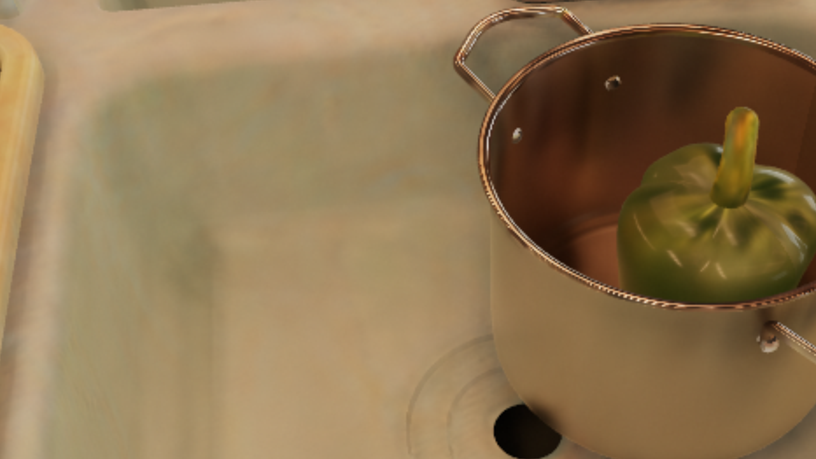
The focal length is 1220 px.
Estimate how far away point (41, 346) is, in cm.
24.9
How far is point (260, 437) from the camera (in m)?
0.30
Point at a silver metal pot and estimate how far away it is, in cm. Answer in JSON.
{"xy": [608, 379], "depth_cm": 27.4}
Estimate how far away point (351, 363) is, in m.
0.32
